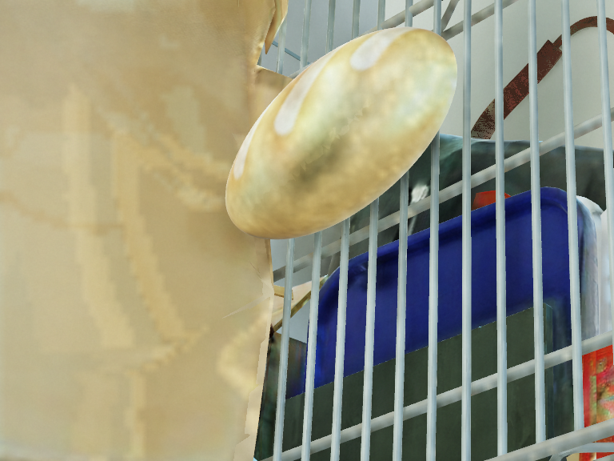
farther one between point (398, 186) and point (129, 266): point (398, 186)
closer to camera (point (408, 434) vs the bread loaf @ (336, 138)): the bread loaf @ (336, 138)
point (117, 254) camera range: 32 inches
